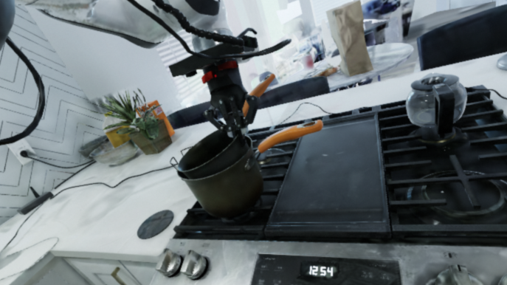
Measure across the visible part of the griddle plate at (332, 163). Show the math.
Real size ≈ 23.2 cm
Edge pixels: (281, 186), (384, 175)
Size in the image = √((384 - 281)² + (186 - 175)²) = 104 px
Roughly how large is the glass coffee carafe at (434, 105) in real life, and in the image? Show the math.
Real size ≈ 12.6 cm
Edge pixels: (428, 126), (444, 74)
Size in the image = √((444 - 428)² + (126 - 74)²) = 54 px
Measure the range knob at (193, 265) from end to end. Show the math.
Real size ≈ 4.5 cm
Edge pixels: (183, 260), (203, 270)
Size in the image = √((203 - 183)² + (270 - 260)²) = 22 px
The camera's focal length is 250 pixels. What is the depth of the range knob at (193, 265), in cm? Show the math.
Distance from the camera = focal length × real size / size in the image = 250 × 4.5 / 22 = 51.1 cm
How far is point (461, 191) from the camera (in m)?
0.483
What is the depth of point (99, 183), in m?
1.183
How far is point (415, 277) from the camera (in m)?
0.371
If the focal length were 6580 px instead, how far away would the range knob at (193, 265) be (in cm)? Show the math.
Distance from the camera = focal length × real size / size in the image = 6580 × 4.5 / 22 = 1345.9 cm
